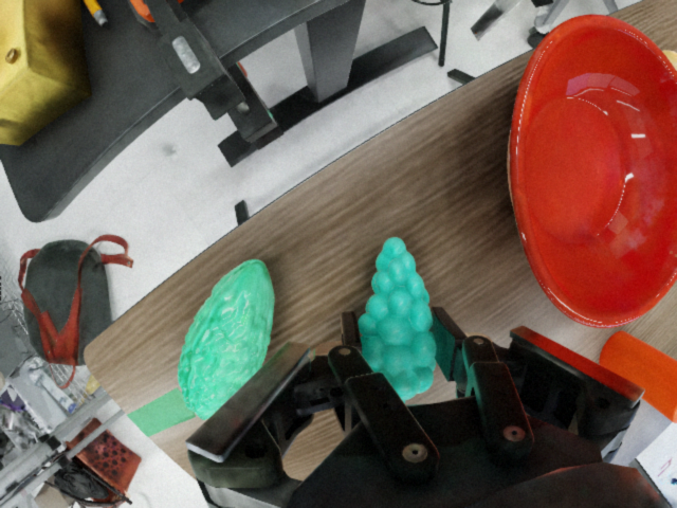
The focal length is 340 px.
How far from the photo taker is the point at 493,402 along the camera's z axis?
8.1cm

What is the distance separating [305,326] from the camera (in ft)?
0.608

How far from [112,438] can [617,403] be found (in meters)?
1.532

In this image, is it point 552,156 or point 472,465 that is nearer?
point 472,465

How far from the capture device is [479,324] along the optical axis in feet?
0.622

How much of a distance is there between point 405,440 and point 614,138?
219mm

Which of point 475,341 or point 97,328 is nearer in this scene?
point 475,341

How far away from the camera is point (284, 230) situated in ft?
0.566

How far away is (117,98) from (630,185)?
1.038 feet

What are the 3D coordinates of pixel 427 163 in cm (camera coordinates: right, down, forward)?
(4.6, -4.6, 16.7)

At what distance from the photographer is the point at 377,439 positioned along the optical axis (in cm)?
7.4

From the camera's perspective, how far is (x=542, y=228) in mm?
172

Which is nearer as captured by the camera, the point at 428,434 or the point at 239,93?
the point at 428,434

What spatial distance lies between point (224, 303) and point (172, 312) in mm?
60

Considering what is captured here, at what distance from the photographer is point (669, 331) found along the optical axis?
20.5 cm

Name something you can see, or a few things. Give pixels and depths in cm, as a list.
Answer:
- bar clamp (254, 121): 20.0 cm
- red bowl (570, 132): 16.0 cm
- green bumpy vegetable (230, 352): 14.3 cm

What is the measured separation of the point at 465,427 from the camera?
3.19 inches

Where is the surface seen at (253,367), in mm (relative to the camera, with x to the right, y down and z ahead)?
(-41, 54, 154)
